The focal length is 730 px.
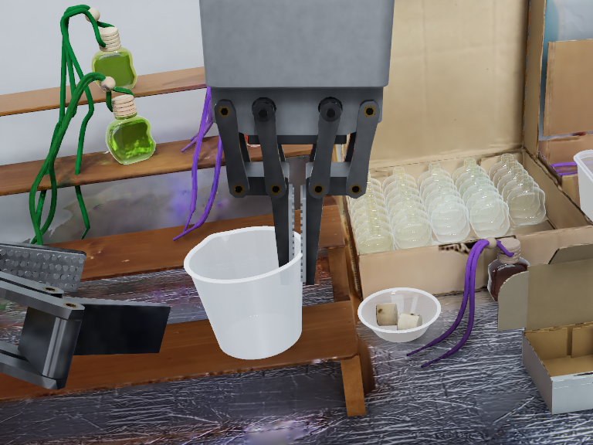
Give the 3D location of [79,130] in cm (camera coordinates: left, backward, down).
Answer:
(24.4, -81.7, -10.4)

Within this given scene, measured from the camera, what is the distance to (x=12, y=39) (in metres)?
0.774

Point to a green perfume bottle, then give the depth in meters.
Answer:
(136, 140), 0.620 meters

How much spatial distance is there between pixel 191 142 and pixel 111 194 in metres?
0.244

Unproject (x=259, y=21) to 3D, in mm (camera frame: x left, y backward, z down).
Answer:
(18, -353, -98)

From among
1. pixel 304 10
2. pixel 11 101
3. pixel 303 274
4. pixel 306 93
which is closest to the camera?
pixel 304 10

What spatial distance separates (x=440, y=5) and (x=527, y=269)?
326mm

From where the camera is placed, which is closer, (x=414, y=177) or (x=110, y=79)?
(x=110, y=79)

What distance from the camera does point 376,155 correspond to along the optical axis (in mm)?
823

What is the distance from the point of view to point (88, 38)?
0.774 metres

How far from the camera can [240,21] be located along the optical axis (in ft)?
1.158

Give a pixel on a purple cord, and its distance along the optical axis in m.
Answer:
(469, 263), 0.606 m

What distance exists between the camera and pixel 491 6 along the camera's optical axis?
28.74 inches

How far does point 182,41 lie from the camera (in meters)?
0.776

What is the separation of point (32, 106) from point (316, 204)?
1.203 feet

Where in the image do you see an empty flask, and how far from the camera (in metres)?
(442, 217), 0.734 metres

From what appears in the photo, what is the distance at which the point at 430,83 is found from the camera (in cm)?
77.5

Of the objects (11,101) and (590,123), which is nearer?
(11,101)

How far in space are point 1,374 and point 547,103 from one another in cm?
60.5

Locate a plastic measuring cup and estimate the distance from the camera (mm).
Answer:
[238,280], 397 mm

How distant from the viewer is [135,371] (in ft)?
1.705
